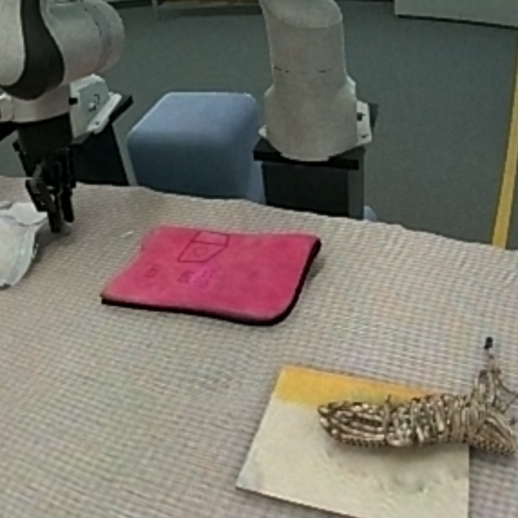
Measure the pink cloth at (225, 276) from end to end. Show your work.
Actual size: about 23.3 cm
Edges: (121, 270), (304, 282)
Size in the image = sqrt((304 - 121)^2 + (282 - 270)^2) = 183 px
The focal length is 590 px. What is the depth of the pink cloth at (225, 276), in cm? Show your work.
Depth = focal length * actual size / size in the image = 590 * 23.3 / 183 = 75.1 cm
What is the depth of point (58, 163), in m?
0.756
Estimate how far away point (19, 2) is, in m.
0.513
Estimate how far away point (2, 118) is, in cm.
70.9
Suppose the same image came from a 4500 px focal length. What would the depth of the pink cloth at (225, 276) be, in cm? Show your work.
Depth = focal length * actual size / size in the image = 4500 * 23.3 / 183 = 573.0 cm
